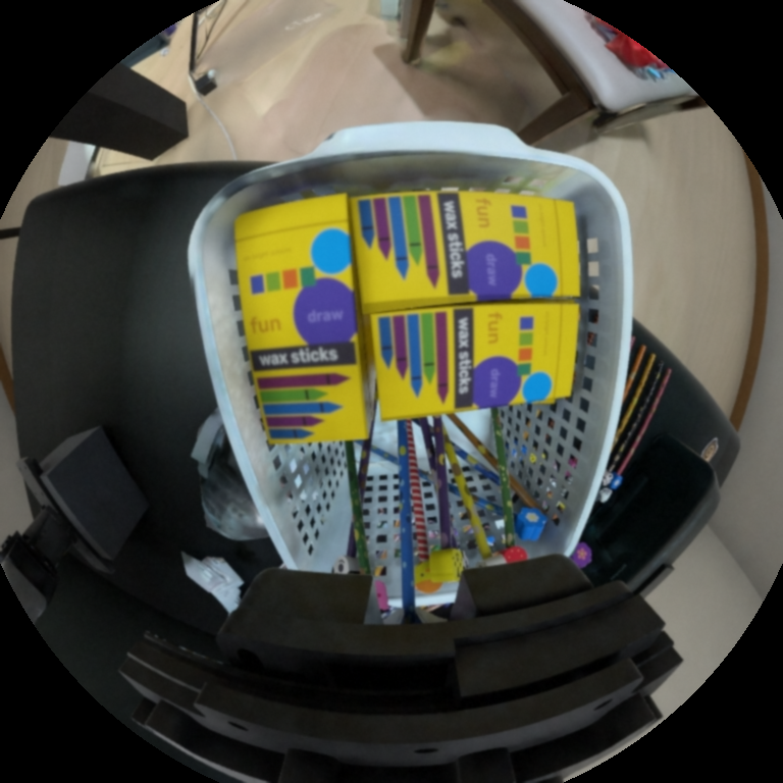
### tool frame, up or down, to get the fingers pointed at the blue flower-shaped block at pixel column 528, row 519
Up

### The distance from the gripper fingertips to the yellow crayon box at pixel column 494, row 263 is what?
17.1 cm

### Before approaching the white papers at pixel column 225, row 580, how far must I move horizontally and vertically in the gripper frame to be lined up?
Left by 24.7 cm; down by 18.0 cm

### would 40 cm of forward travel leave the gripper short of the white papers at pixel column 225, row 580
No

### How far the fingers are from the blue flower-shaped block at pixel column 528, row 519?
10.9 cm

